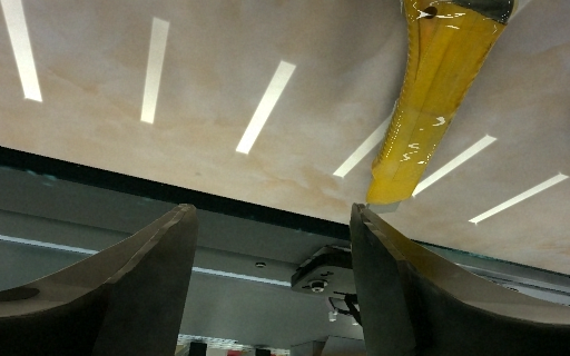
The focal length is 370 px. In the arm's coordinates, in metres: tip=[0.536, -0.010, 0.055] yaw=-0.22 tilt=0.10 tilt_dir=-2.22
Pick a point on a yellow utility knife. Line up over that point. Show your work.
Yellow utility knife: pixel (442, 35)
Going straight down, the gripper lands at: (278, 105)
Gap right in the image ≈ 0.050 m
Gap up in the image ≈ 0.046 m
Image right, in the arm's axes = (cos(yaw), sin(yaw)) = (cos(-0.22), sin(-0.22)) = (0.976, -0.218)
Image up, in the arm's axes = (-sin(yaw), cos(yaw)) = (0.218, 0.976)
Move = gap right · image right + gap up · image up = 0.050 · (0.976, -0.218) + 0.046 · (0.218, 0.976) = (0.059, 0.034) m
Target = tip + move = (0.536, -0.010) + (0.059, 0.034) = (0.595, 0.024) m
Length of the move = √(0.059² + 0.034²) = 0.068 m
Lined up already (within 0.02 m)? 0.068 ≥ 0.02, so no
